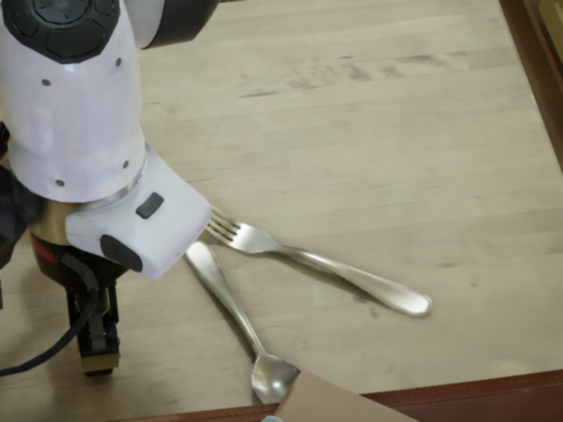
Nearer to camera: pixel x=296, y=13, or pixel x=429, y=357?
Pixel x=429, y=357 is closest.
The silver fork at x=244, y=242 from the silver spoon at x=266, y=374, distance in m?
I'd say 0.13 metres.
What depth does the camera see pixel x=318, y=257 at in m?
Around 1.26 metres.
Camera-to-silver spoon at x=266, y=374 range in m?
The depth is 1.20 metres.
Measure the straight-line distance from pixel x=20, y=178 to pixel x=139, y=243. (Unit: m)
Straight line: 0.09 metres.
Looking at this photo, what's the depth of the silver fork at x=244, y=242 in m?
Close to 1.28 metres.
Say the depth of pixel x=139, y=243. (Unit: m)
Roughly 1.01 metres from the viewpoint.
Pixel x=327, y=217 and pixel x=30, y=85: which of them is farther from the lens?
The more distant is pixel x=327, y=217.
